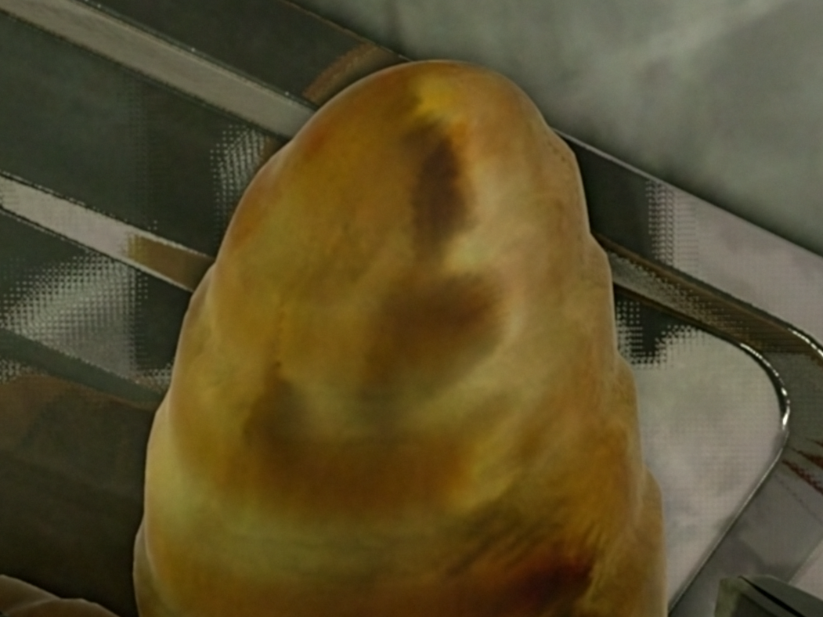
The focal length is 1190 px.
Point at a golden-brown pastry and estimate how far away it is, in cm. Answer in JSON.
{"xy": [337, 598], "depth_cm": 14.4}
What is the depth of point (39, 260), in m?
0.17
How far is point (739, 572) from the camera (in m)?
0.20
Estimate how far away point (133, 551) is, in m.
0.20
